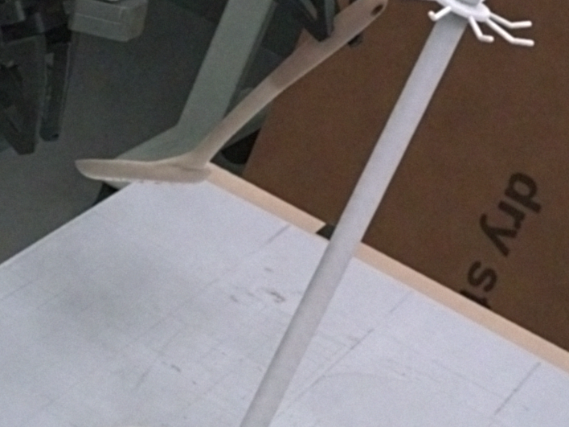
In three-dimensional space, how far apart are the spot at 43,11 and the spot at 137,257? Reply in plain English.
distance from the spot at 43,11 to the spot at 137,257 is roughly 0.59 meters
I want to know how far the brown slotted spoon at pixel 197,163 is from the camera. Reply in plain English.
Seen from the camera, the brown slotted spoon at pixel 197,163 lies at a depth of 2.63 meters.
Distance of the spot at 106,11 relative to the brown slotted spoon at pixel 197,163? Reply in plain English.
As the crow flies, the brown slotted spoon at pixel 197,163 to the spot at 106,11 is 0.34 meters.
